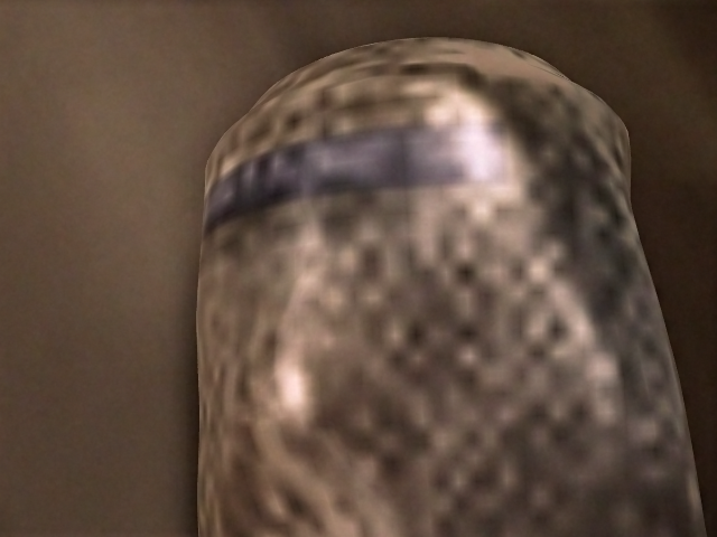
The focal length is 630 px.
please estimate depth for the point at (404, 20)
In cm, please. ~11.6 centimeters
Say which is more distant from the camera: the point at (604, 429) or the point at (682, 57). the point at (682, 57)
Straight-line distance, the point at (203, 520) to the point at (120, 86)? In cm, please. ~7.2 centimeters
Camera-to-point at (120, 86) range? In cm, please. ~10.2 centimeters
